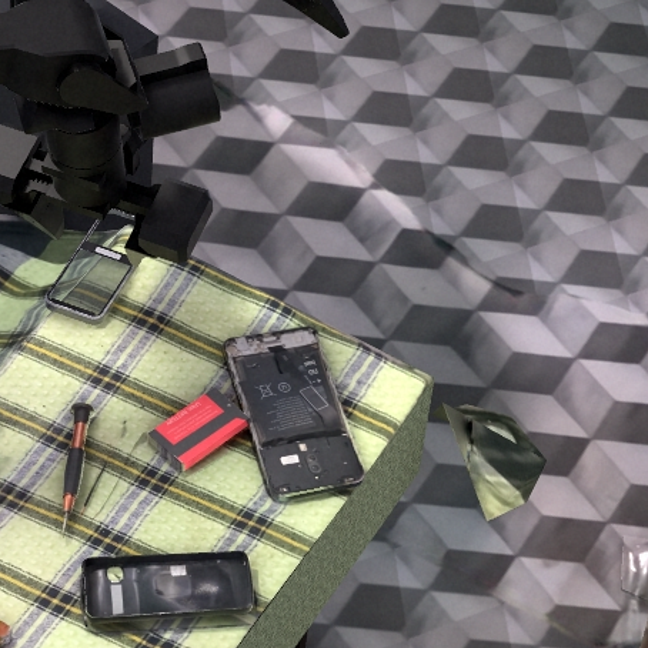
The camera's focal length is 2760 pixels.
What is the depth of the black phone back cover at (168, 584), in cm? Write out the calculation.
Physical size: about 12.6 cm
Edges: (84, 591), (252, 579)
Apparent size = sqrt((252 - 84)^2 + (591 - 579)^2) = 168 px
Depth = focal length * physical size / apparent size = 2760 * 12.6 / 168 = 207.0 cm
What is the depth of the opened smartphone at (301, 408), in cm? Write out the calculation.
Physical size: about 7.9 cm
Edges: (248, 427), (339, 396)
Apparent size = sqrt((339 - 248)^2 + (427 - 396)^2) = 96 px
Depth = focal length * physical size / apparent size = 2760 * 7.9 / 96 = 227.1 cm
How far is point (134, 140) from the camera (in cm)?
215.9
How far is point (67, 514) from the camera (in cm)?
209.2
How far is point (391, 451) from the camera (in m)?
2.194
